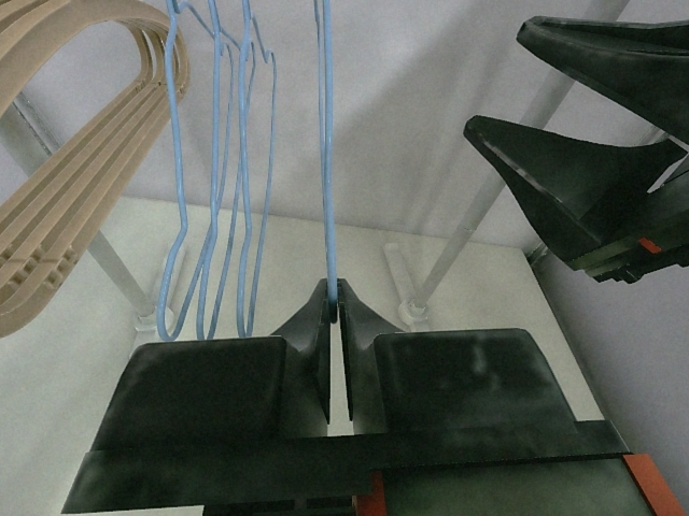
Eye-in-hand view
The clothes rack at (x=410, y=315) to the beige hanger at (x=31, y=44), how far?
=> 55.2 centimetres
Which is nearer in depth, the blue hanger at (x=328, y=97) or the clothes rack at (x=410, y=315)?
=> the blue hanger
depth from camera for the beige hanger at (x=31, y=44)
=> 15.1 centimetres
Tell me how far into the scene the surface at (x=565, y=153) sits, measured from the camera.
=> 13.3 centimetres
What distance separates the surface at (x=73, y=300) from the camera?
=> 50.5 centimetres
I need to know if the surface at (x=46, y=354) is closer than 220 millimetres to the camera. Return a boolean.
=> false
